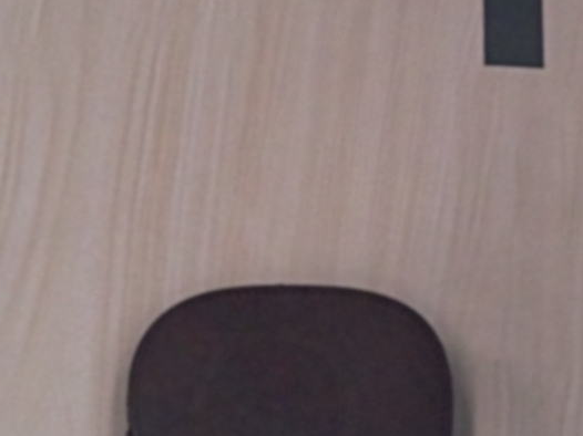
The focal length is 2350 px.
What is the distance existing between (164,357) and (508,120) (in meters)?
0.17

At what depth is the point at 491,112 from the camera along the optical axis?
34.40 inches

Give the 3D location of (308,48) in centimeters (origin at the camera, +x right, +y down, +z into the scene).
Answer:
(0.6, -6.4, 88.7)

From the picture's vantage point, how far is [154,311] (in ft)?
2.73

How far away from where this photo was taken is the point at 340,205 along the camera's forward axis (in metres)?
0.85

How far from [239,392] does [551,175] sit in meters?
0.15

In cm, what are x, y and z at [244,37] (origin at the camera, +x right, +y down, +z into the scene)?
(-1.8, -6.9, 88.9)

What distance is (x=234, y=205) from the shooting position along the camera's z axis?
2.799ft

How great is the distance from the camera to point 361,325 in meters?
0.80

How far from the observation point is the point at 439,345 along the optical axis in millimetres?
797

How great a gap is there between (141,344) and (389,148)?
0.13m

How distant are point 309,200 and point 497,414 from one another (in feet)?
0.35

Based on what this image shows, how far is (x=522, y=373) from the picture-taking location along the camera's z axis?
821 millimetres

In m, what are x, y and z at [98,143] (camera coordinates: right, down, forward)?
(-0.071, -0.028, 0.866)

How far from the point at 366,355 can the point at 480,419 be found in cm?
5.1

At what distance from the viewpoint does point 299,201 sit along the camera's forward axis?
0.85 m

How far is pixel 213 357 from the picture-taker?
31.11 inches

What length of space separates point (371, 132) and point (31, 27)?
0.447 feet
